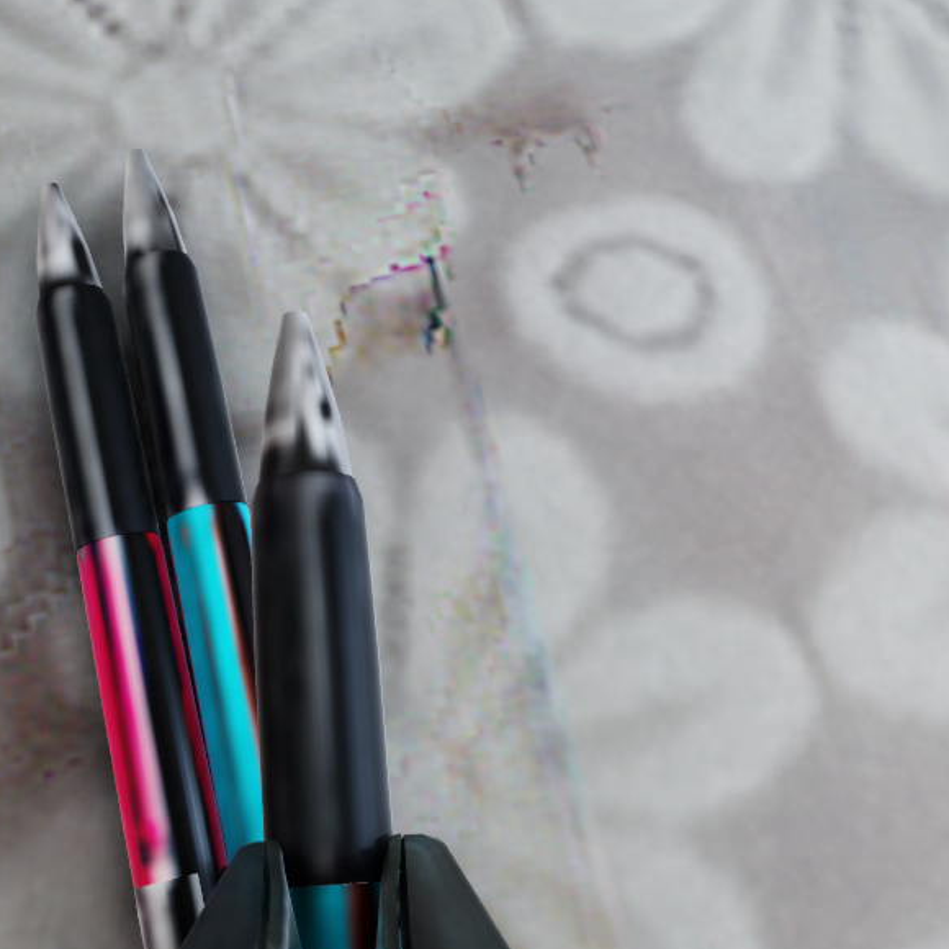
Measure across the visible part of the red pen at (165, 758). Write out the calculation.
True span ~ 1.0 cm
Endpoints: (113, 768), (205, 752)
Span in the image = sqrt((205 - 113)**2 + (768 - 752)**2) = 93 px
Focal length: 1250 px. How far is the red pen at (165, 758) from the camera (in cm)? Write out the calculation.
Depth = focal length * true span / span in the image = 1250 * 1.0 / 93 = 13.4 cm
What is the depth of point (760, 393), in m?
0.162
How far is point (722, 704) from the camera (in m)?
0.150
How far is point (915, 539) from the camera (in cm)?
15.6
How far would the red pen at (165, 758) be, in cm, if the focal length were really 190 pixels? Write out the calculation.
Depth = focal length * true span / span in the image = 190 * 1.0 / 93 = 2.0 cm
